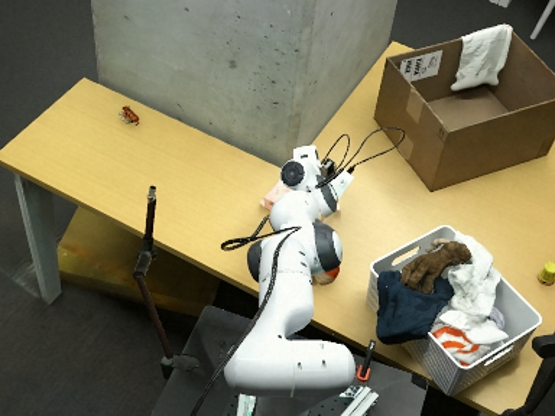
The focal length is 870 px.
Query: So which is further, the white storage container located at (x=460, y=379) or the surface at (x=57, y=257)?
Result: surface at (x=57, y=257)
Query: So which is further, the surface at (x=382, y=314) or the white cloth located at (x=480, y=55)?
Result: white cloth located at (x=480, y=55)
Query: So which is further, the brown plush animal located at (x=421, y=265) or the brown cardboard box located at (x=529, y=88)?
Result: brown cardboard box
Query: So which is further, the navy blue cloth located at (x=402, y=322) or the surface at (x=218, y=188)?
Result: surface at (x=218, y=188)
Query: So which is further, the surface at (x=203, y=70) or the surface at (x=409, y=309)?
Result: surface at (x=203, y=70)
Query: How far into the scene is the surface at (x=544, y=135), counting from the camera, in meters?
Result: 2.77
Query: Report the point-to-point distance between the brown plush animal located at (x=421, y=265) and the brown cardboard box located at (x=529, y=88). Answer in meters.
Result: 0.88
